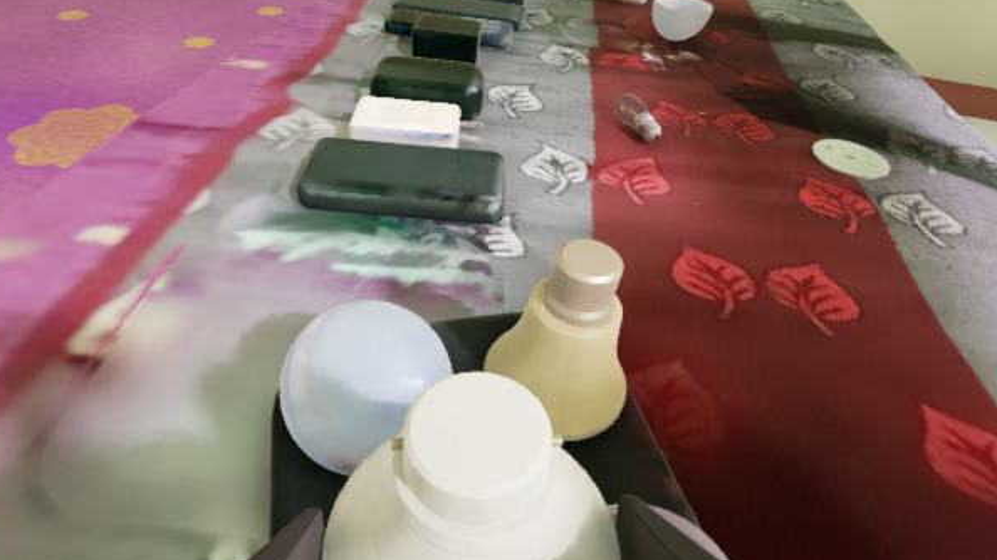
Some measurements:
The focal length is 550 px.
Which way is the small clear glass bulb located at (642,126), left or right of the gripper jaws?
Right

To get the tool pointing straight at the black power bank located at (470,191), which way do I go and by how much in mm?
4mm to the right; 19mm up

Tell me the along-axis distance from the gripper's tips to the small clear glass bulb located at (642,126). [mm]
365mm

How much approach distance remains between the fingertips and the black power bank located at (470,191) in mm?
251mm

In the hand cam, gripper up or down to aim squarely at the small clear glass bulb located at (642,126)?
Up

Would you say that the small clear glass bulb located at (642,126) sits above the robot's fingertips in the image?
Yes

